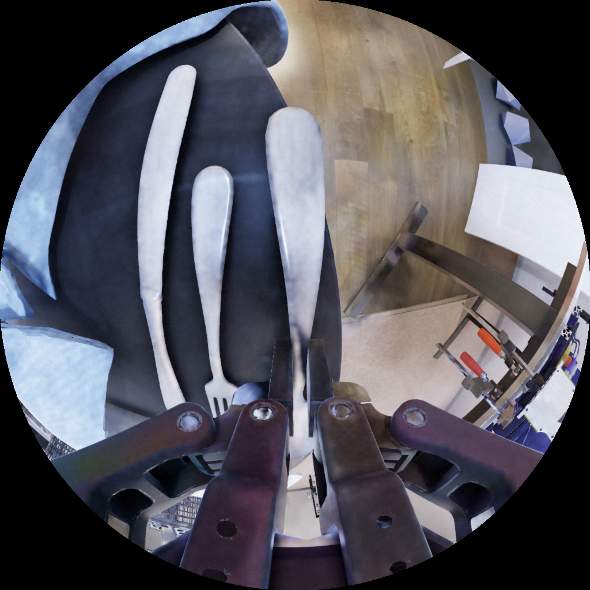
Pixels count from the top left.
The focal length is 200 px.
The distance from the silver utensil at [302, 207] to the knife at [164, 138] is 6.2 centimetres.
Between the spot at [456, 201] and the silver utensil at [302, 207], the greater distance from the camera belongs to the spot at [456, 201].
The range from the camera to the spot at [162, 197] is 6.1 centimetres.
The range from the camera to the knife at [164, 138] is 5.0 centimetres.
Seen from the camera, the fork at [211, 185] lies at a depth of 6.4 centimetres.
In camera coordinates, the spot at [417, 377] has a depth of 143.7 centimetres.
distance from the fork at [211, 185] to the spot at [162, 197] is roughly 2.1 centimetres
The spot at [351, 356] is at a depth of 115.8 centimetres.
